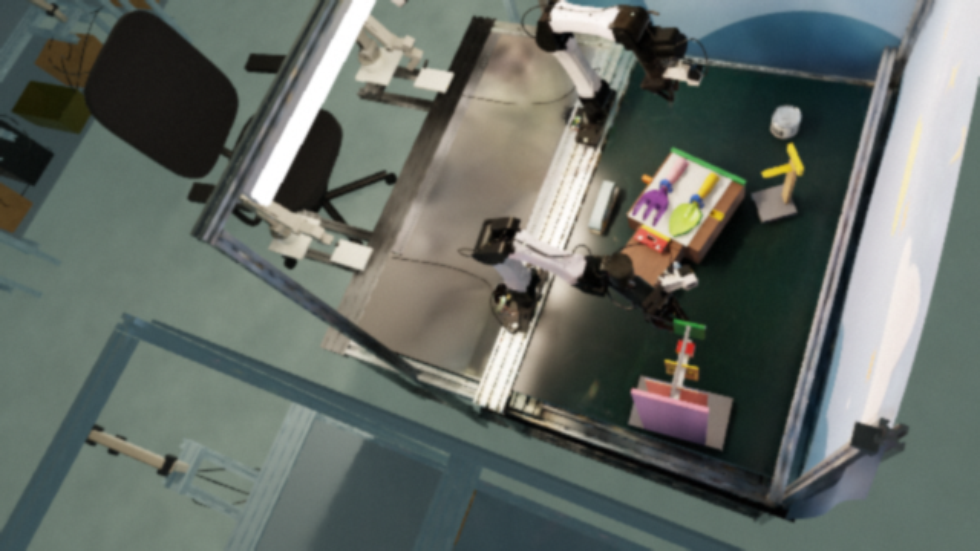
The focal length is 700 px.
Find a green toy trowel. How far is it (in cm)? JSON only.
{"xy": [686, 221], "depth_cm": 184.3}
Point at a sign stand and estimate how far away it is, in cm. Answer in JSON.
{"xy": [780, 202], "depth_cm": 186.9}
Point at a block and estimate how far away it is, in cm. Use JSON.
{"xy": [711, 228], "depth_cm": 182.3}
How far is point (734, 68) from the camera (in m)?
2.105
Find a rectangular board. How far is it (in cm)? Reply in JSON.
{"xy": [682, 181], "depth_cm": 189.1}
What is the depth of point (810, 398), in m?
1.703
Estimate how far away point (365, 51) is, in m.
2.290
